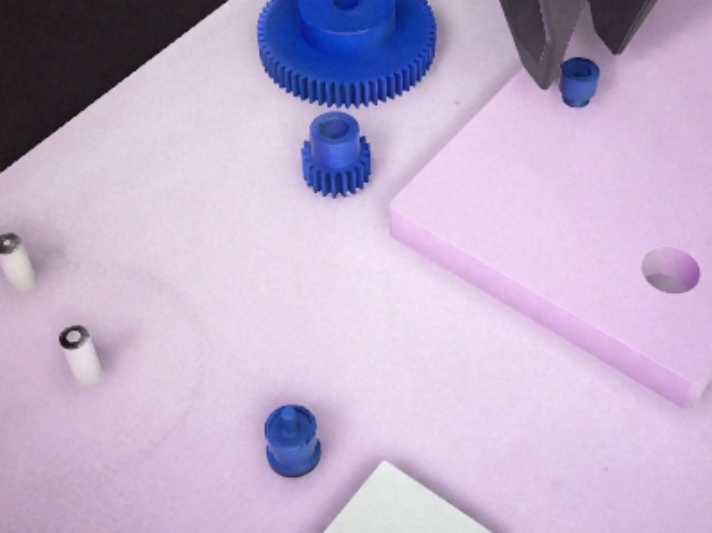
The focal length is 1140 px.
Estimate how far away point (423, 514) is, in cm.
28.4
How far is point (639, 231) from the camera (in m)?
0.338
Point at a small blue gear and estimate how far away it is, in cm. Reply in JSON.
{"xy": [331, 156], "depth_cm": 34.9}
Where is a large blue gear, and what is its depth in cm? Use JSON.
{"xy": [306, 33], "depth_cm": 38.6}
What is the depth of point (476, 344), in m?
0.327
